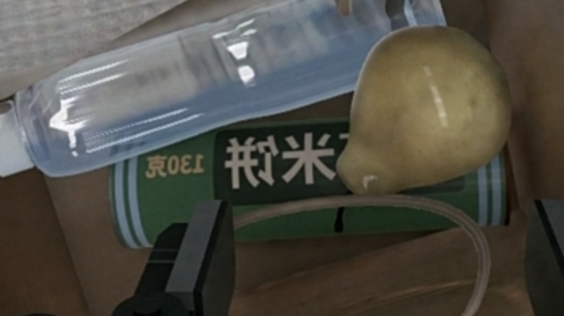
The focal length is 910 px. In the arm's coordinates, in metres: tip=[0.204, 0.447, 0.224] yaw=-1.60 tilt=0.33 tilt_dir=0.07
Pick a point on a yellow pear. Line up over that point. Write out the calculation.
Yellow pear: pixel (428, 124)
Spot straight below the gripper: (385, 135)
Gap right in the picture ≈ 0.019 m
Gap up in the picture ≈ 0.006 m
Picture right, in the arm's axes = (cos(yaw), sin(yaw)) = (cos(-1.60), sin(-1.60)) = (-0.029, -1.000)
Picture up, in the arm's axes = (-sin(yaw), cos(yaw)) = (1.000, -0.029)
Move = gap right × picture right + gap up × picture up = 0.019 × (-0.029, -1.000) + 0.006 × (1.000, -0.029) = (0.005, -0.019) m
New position = tip + move = (0.204, 0.447) + (0.005, -0.019) = (0.209, 0.428) m
Length of the move = √(0.005² + (-0.019)²) = 0.01965 m
Lined up already (within 0.02 m)? 0.01965 < 0.02, so yes
